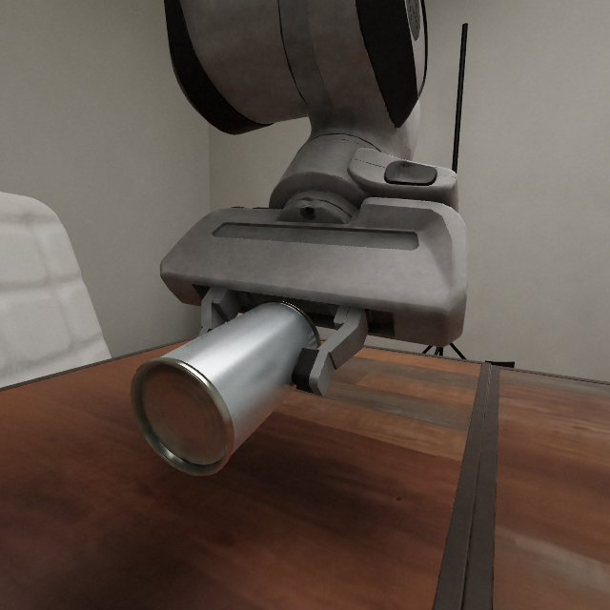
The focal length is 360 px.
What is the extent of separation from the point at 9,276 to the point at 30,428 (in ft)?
3.03

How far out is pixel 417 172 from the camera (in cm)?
21.9

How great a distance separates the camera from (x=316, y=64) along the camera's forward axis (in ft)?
0.73

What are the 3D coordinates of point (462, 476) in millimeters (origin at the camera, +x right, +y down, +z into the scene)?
(105, 114, 240)

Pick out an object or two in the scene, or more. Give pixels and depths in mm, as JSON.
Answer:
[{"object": "silver can", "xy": [206, 383], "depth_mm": 135}]

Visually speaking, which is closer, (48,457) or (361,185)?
(361,185)

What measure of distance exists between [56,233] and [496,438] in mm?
1371

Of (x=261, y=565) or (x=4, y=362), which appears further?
(x=4, y=362)

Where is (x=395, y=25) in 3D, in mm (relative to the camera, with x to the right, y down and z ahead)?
(52, -161, 207)

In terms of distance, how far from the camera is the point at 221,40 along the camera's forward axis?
23.8cm

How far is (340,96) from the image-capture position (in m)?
0.24

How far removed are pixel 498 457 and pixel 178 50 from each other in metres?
0.37

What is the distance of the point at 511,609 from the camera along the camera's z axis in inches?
5.95

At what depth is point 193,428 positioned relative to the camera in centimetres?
14.9

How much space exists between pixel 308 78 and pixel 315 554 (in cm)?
27.4

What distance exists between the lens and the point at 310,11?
0.681ft

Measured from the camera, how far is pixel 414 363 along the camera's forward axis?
1.592 ft

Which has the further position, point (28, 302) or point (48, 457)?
point (28, 302)
